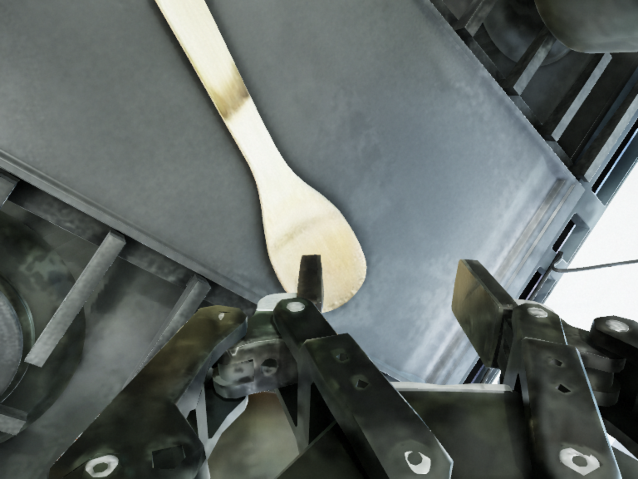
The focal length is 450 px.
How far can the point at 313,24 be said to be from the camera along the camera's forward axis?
272 millimetres

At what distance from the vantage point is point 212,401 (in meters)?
0.117

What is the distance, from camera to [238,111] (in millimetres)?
260

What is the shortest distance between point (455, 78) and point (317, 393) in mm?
288

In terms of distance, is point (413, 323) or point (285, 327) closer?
point (285, 327)

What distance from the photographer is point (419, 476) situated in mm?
66

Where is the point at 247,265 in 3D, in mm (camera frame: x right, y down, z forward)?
(-47, 17, 295)

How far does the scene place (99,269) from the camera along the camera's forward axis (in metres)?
0.253

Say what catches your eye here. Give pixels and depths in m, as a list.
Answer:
- wooden spoon [318,228]: 0.302 m
- thin dark cable [565,269]: 0.379 m

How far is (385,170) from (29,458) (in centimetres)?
32.3

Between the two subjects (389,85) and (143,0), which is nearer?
(143,0)

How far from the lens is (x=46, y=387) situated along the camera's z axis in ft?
0.985

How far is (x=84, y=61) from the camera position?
0.755 feet

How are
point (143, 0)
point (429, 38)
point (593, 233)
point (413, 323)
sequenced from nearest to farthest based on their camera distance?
point (143, 0), point (429, 38), point (413, 323), point (593, 233)

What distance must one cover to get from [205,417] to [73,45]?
0.694 feet

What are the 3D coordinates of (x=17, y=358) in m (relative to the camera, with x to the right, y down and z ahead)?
(-0.187, 0.074, 0.277)

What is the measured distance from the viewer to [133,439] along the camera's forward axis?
0.246ft

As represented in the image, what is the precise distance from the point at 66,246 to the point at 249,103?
0.152 meters
